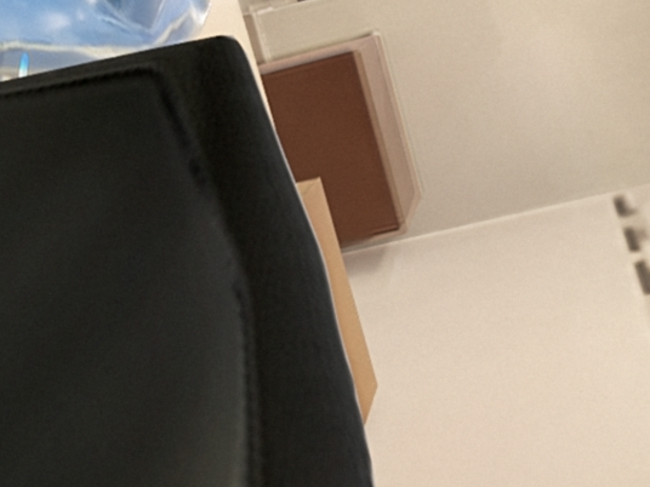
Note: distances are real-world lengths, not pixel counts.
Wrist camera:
The spot at column 146, row 469 and the spot at column 142, row 49 are 50 cm apart.
The spot at column 290, row 222 and the spot at column 190, row 51 are 5 cm apart.
The spot at column 7, row 103 and the spot at column 63, row 275 are 5 cm apart.
The spot at column 190, row 51 and the spot at column 146, row 469 differ in depth, and the closer of them is the spot at column 146, row 469.
The spot at column 7, row 103 lies at roughly 26 cm from the camera.
For the spot at column 142, row 49 versus the spot at column 63, row 275, closer to the camera is the spot at column 63, row 275.
